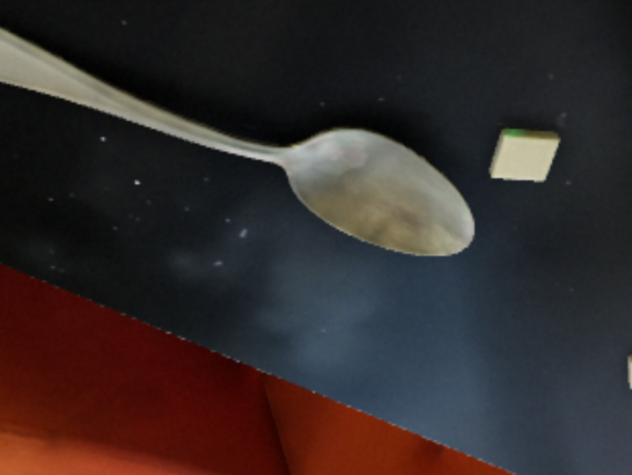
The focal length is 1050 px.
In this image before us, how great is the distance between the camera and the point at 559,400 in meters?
0.445

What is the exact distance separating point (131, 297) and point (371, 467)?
0.533 m

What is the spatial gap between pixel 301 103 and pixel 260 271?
0.257 ft

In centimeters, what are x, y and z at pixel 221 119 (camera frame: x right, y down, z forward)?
(-3.0, -3.8, 33.2)

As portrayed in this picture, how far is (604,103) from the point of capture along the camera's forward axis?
333 mm

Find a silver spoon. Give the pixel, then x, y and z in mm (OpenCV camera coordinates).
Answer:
(422, 216), at (35, -7, 350)

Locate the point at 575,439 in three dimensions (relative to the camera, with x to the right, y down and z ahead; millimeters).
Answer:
(113, 88, 466)

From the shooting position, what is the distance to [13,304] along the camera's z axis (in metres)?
0.927

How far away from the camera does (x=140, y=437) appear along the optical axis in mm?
909

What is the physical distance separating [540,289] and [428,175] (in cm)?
8.5

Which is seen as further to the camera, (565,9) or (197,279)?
(197,279)

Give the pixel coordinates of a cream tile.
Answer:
(524, 162)

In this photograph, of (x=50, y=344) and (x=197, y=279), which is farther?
(x=50, y=344)

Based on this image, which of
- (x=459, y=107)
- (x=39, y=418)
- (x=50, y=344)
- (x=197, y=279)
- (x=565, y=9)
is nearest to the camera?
(x=565, y=9)

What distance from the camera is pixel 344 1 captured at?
0.303 metres

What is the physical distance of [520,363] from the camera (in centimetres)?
42.7

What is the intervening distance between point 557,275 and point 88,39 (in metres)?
0.191

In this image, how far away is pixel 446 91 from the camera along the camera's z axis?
1.074 feet

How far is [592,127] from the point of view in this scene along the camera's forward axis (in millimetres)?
340
